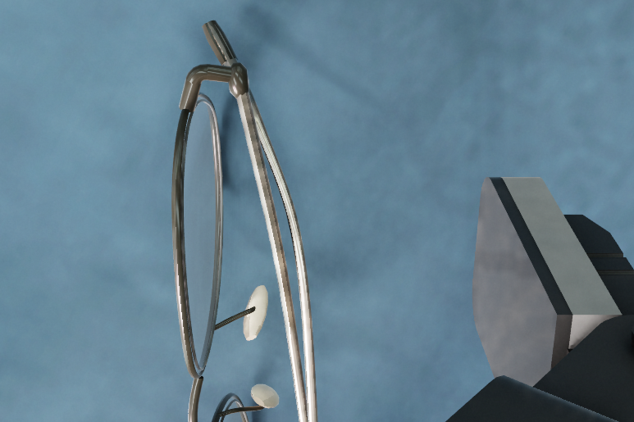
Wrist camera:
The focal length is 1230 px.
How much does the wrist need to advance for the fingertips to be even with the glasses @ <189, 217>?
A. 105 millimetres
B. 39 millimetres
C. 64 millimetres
C
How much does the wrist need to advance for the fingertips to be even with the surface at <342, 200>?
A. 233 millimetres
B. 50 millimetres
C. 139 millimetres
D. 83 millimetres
D
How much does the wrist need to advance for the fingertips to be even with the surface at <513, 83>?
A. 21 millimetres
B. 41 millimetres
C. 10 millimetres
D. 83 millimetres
D
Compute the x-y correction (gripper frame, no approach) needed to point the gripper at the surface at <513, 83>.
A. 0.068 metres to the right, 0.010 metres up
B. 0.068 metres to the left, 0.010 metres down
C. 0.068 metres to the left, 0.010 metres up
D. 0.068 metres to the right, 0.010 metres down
D
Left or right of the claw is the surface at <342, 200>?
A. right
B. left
A
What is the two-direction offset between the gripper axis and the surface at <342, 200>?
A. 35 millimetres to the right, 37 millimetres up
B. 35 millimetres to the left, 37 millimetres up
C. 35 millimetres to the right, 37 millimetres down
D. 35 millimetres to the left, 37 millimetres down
C
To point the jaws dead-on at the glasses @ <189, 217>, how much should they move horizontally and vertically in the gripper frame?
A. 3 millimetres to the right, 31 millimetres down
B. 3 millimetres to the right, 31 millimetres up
A
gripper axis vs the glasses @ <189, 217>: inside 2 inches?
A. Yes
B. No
A
